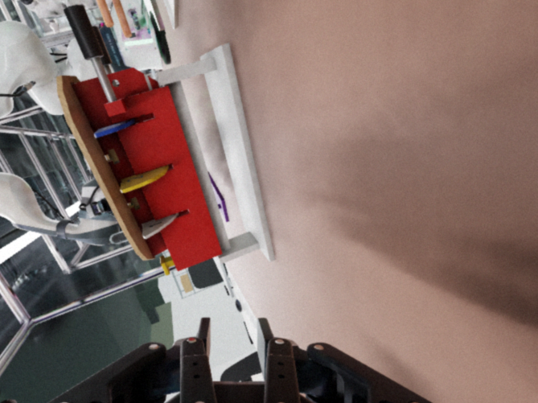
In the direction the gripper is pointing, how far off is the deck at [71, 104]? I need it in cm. 13.4
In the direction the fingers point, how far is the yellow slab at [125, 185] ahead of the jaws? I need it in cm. 18.6
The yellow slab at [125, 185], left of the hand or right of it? left
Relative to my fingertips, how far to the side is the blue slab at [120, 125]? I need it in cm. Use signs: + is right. -13.8
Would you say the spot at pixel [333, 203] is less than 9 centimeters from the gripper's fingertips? no
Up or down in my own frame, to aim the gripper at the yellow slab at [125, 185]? up
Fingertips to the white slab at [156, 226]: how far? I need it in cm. 26.7
